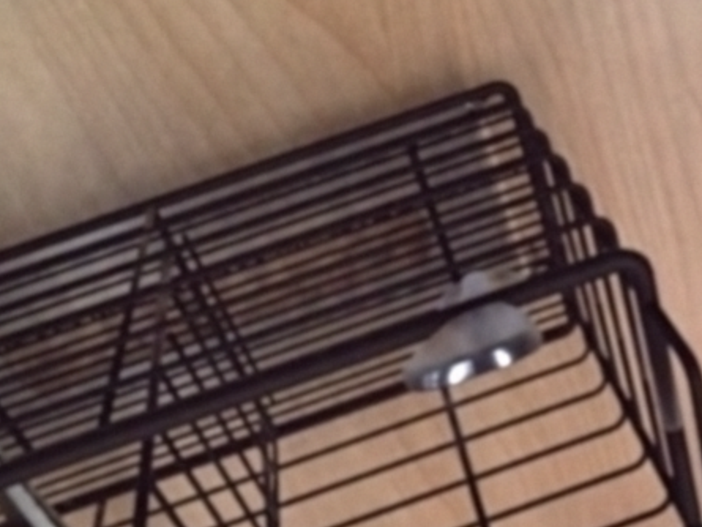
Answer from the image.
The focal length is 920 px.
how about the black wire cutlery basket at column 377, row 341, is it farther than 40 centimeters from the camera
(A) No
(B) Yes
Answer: A
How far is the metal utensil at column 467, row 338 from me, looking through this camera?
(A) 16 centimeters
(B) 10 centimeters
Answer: B
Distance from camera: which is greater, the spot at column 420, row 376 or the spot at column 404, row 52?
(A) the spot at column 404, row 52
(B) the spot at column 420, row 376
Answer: A
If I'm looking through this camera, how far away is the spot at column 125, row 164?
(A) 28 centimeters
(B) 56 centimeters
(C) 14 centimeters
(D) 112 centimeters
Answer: A
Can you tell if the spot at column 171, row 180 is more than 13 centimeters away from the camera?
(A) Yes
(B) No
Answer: A
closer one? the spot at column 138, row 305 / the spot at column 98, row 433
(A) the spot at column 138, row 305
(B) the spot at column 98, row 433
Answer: B
